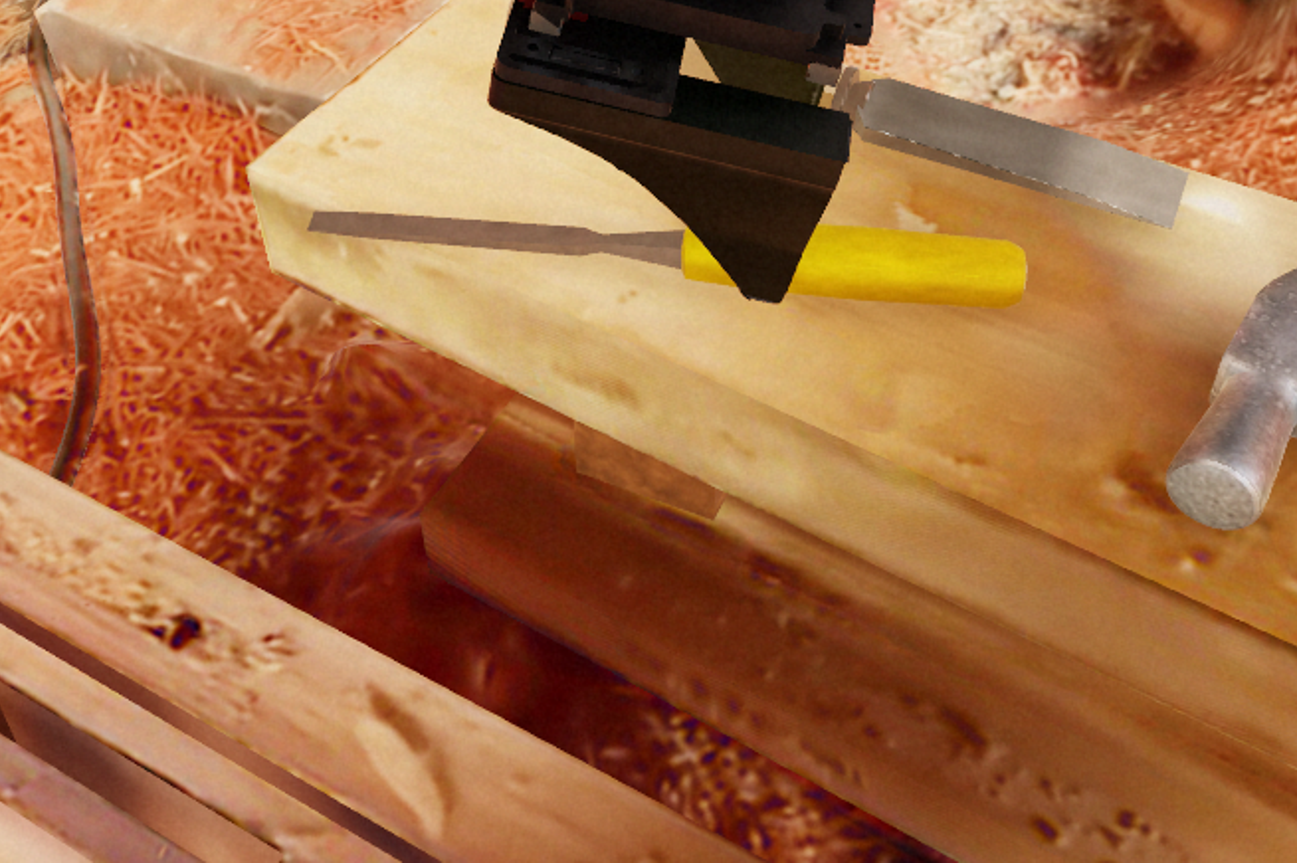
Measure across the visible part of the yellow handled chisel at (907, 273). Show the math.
Physical size ≈ 2.4 cm
Opposite edges: (905, 302), (912, 231)
Apparent size = sqrt((912 - 905)^2 + (302 - 231)^2) = 71 px
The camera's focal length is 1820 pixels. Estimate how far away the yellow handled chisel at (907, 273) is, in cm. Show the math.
Depth = focal length * physical size / apparent size = 1820 * 2.4 / 71 = 61.5 cm
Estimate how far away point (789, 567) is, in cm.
71.6
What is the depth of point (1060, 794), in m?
0.64
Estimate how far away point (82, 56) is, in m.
1.07
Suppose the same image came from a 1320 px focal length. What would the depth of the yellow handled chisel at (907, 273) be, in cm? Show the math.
Depth = focal length * physical size / apparent size = 1320 * 2.4 / 71 = 44.6 cm
